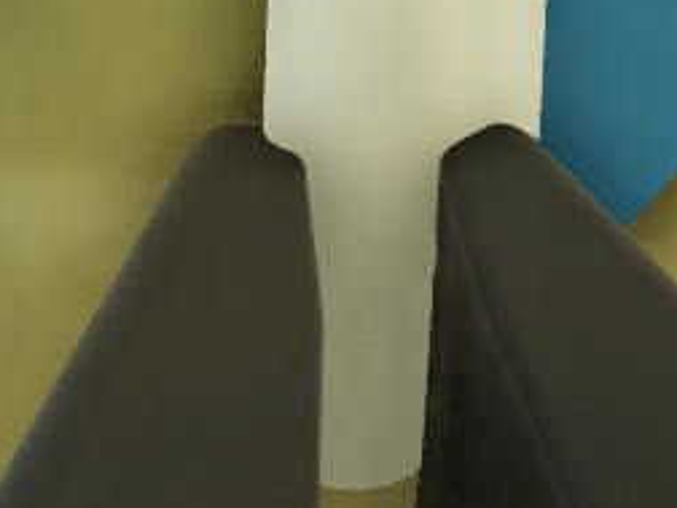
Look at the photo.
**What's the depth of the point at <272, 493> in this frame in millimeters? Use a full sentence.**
Relative to the camera, the point at <272, 493> sits at a depth of 53 mm.

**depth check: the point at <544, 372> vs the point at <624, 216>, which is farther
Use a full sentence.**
Depth comparison of the point at <544, 372> and the point at <624, 216>: the farther is the point at <624, 216>.

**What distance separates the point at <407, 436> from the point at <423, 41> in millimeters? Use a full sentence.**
Measured point to point, the point at <407, 436> and the point at <423, 41> are 15 mm apart.

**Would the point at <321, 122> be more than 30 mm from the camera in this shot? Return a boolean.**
true

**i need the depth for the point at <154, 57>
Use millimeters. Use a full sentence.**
The z-distance from the camera to the point at <154, 57> is 91 mm.

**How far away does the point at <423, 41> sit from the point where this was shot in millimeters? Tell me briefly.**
The depth of the point at <423, 41> is 72 mm.

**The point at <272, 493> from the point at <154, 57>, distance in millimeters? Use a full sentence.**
From the point at <272, 493> to the point at <154, 57> it is 40 mm.

